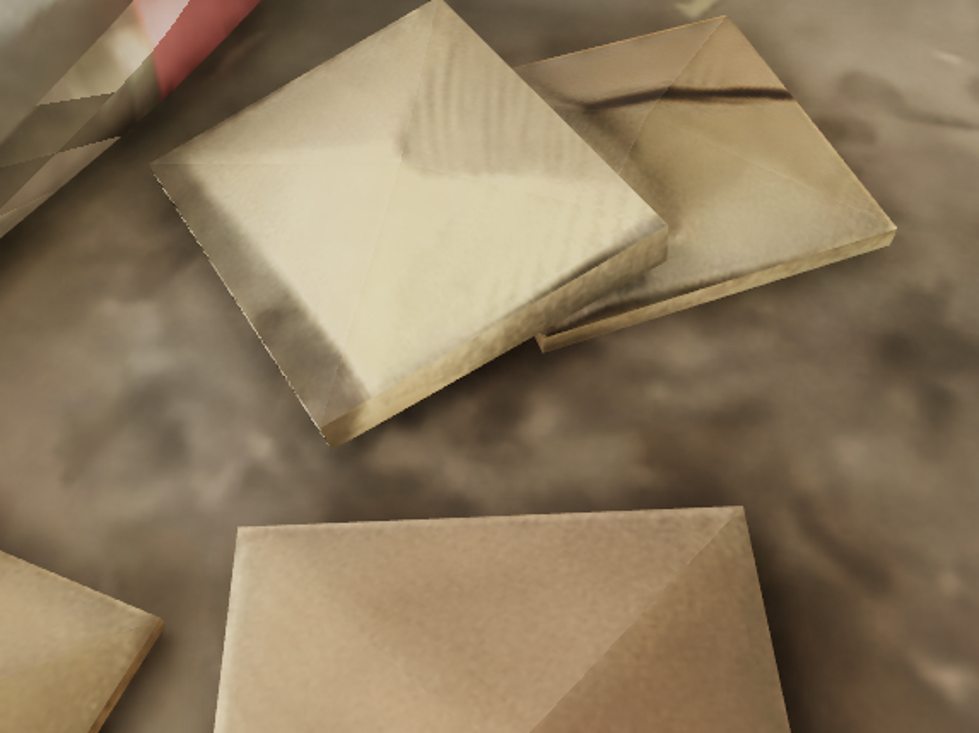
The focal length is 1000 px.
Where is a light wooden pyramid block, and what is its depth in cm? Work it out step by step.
Pixel: (426, 255)
Endpoints: (241, 308), (565, 121)
Apparent size = sqrt((565 - 241)**2 + (308 - 121)**2) = 374 px
Real size ~ 6.3 cm
Distance from the camera = focal length * real size / apparent size = 1000 * 6.3 / 374 = 16.8 cm
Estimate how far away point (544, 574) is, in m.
0.132
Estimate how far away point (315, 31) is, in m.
0.219
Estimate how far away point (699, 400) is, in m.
0.159
